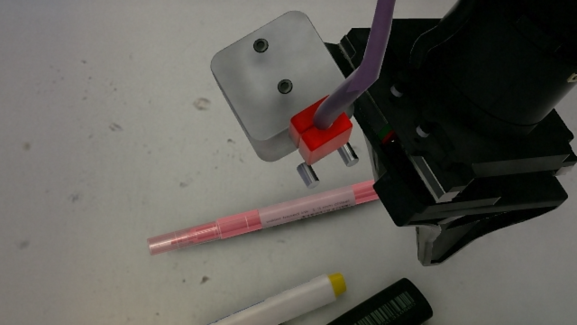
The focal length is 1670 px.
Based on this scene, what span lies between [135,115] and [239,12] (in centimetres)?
8.1

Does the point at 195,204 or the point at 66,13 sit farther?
the point at 66,13

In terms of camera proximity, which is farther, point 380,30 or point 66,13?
point 66,13

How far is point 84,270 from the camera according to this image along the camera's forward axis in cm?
82.9

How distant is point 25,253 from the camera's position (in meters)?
0.835

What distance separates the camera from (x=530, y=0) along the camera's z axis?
24.49 inches

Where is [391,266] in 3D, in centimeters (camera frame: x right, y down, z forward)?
(5.1, 5.1, 82.2)

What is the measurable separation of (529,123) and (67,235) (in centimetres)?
27.7

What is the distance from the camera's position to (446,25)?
0.639m

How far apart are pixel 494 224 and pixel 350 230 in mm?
112

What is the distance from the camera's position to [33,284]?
0.827m

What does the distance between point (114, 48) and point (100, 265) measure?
12.5 cm

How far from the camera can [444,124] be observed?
64.9cm

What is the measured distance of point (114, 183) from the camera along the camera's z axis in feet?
2.789

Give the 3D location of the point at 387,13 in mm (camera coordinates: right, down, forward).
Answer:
(31, -47, 525)

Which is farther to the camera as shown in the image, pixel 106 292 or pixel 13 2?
pixel 13 2

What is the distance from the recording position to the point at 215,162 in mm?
853

